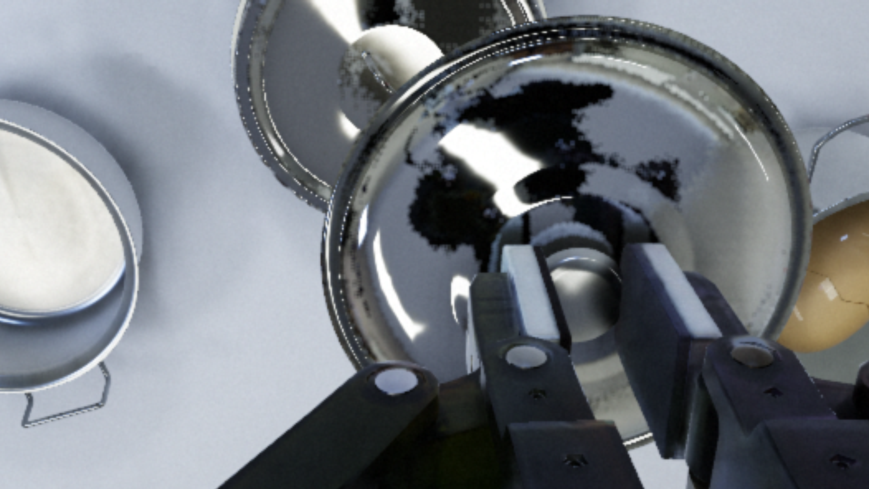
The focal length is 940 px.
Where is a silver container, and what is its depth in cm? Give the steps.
Position in the image: (9, 301)
Edge pixels: (8, 101), (8, 392)
Size in pixels = 392 - 101 = 291 px
True size ~ 9.9 cm
Distance from the camera = focal length * true size / size in pixels = 940 * 9.9 / 291 = 32.0 cm
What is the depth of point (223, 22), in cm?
30.8
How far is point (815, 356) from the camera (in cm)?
36.0
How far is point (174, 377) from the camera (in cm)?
37.0
